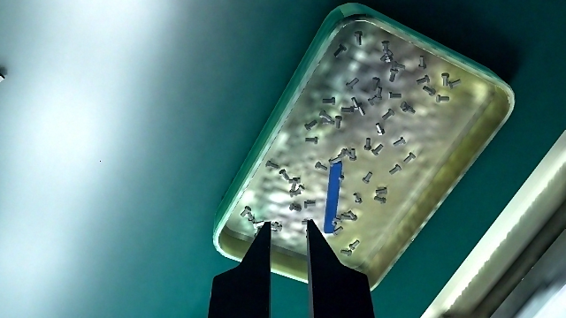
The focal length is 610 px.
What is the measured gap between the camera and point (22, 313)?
220 millimetres

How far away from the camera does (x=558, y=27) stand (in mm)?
180

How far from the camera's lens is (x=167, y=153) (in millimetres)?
190

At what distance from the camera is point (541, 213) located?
0.718 ft

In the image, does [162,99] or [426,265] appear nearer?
[162,99]

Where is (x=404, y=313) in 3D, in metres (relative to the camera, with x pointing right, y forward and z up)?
(0.048, 0.240, -0.061)

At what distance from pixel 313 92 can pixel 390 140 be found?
31mm

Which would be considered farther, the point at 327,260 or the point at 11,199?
the point at 11,199

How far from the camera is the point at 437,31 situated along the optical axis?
0.18 meters

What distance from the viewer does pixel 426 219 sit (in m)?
0.20

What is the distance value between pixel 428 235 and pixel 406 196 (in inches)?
0.96

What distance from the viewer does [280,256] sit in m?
0.21

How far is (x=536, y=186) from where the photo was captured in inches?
8.35

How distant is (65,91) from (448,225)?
5.37 inches

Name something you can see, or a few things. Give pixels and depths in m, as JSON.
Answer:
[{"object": "yellow-green screw tray", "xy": [387, 71], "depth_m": 0.178}, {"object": "blue strip", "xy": [327, 229], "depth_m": 0.206}]

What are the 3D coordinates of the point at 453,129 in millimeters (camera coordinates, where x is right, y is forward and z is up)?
(54, 191, 9)

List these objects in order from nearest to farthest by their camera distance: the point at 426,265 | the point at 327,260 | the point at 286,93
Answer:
the point at 327,260 < the point at 286,93 < the point at 426,265

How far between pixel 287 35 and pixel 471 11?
5.3cm
